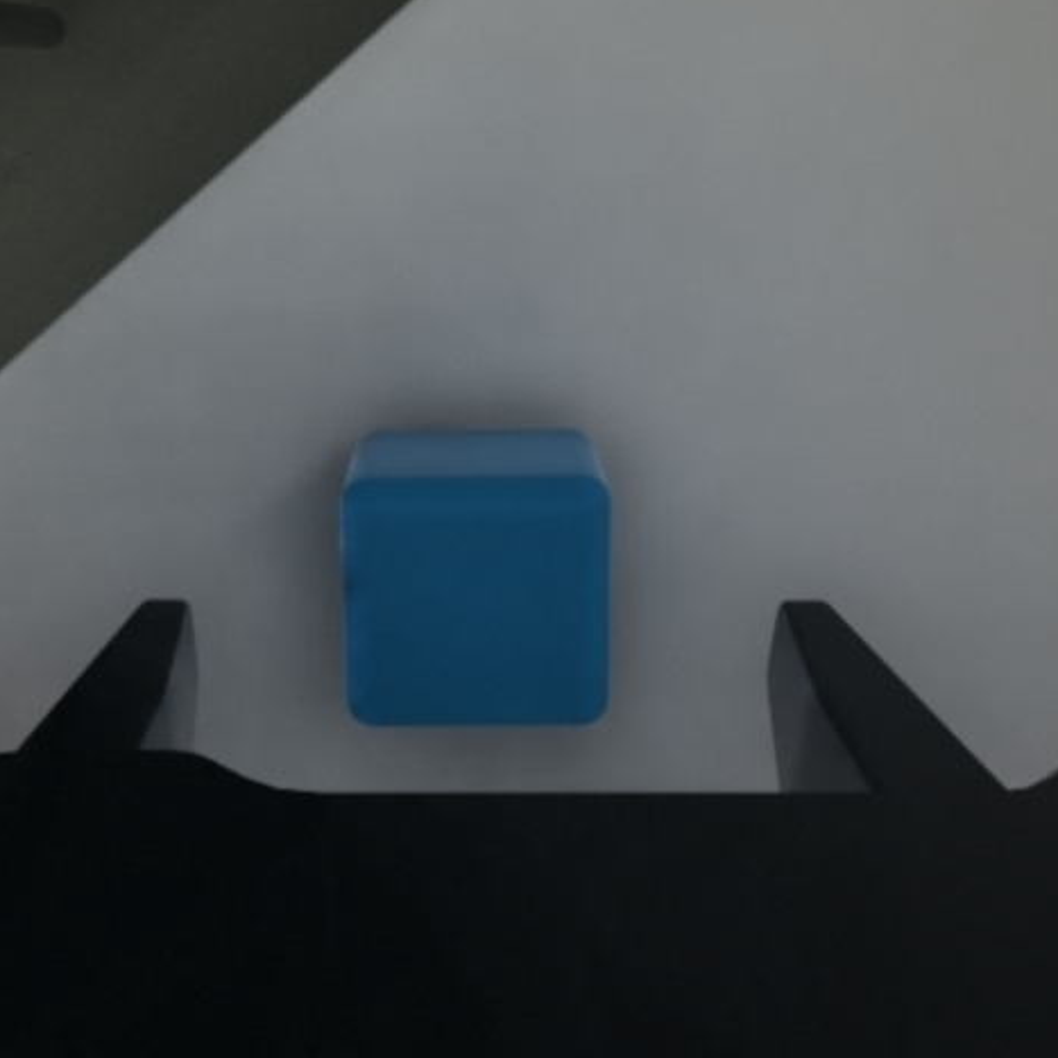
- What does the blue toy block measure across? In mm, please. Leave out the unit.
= 26
